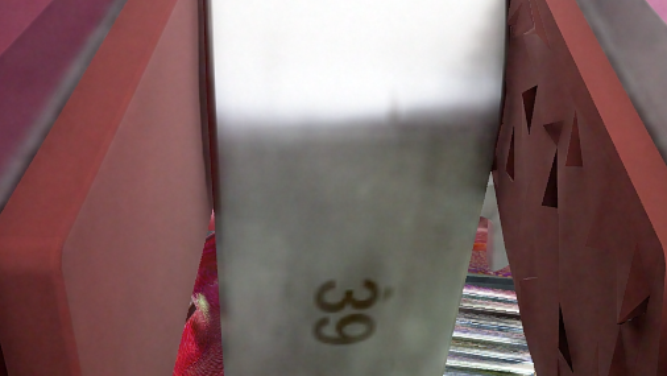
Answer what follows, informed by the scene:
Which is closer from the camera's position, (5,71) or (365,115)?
(5,71)

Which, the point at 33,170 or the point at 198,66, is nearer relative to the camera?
the point at 33,170

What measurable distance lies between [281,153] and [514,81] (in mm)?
18

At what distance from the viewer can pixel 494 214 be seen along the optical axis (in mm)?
219

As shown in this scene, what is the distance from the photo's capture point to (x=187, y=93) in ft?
0.211

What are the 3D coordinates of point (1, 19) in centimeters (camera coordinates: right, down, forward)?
(-11.7, -6.0, 33.1)

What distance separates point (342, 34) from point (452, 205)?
0.058 feet

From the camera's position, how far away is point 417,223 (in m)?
0.077

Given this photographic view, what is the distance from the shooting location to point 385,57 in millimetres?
69

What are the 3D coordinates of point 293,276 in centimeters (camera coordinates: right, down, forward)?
(-0.3, 0.8, 7.9)

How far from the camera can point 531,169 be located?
61mm

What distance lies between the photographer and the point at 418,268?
0.081 meters

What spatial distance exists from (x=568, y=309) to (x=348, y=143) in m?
0.025

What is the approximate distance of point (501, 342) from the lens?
398mm

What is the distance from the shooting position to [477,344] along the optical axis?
398mm

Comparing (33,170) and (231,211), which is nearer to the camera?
(33,170)

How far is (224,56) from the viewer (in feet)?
0.221

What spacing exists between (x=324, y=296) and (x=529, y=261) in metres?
0.024

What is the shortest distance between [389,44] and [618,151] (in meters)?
0.029

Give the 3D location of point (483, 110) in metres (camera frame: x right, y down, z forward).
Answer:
(0.012, -0.006, 0.071)

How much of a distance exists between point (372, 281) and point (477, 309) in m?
0.330
